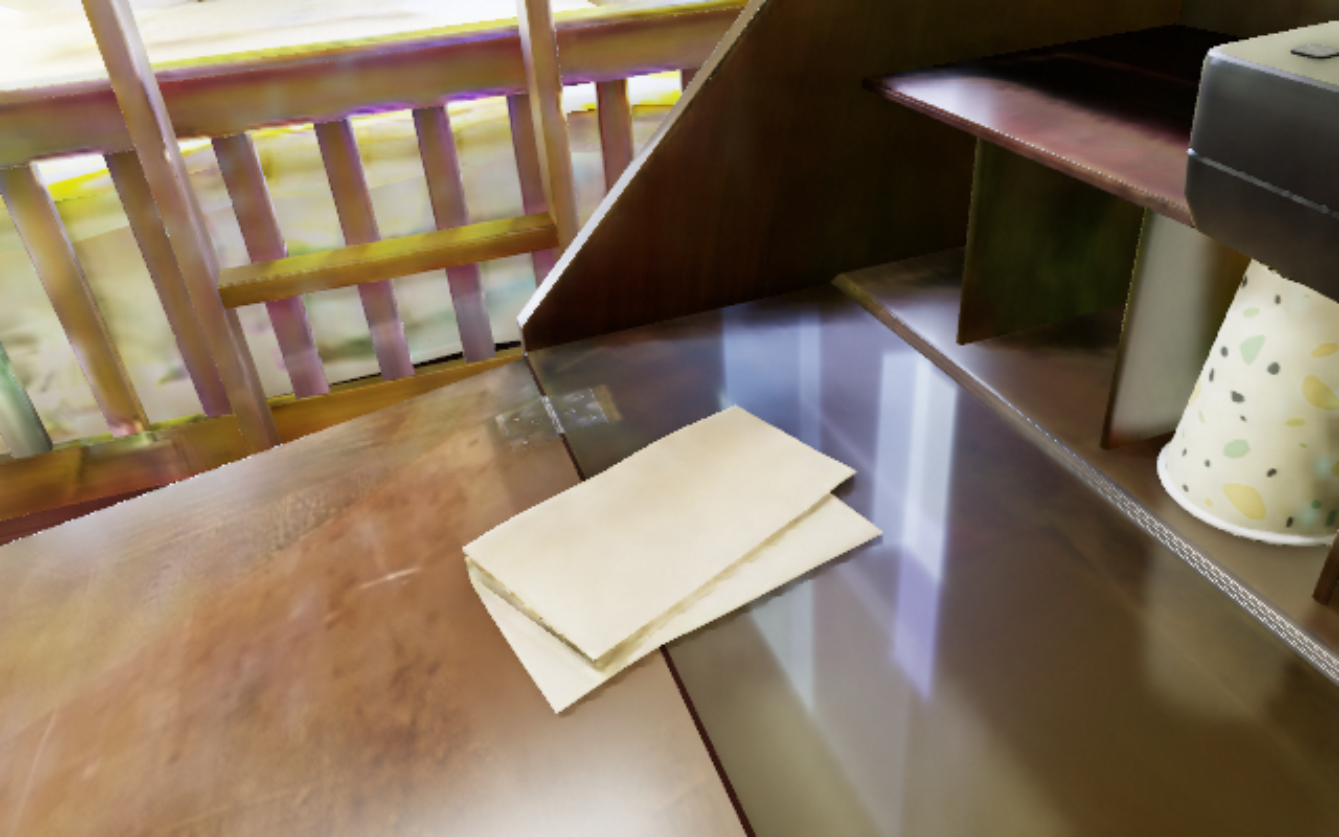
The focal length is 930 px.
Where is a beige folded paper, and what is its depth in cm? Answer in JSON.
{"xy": [549, 593], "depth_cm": 39.8}
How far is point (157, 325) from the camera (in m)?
1.056
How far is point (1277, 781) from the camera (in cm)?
31.0
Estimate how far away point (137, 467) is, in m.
1.091
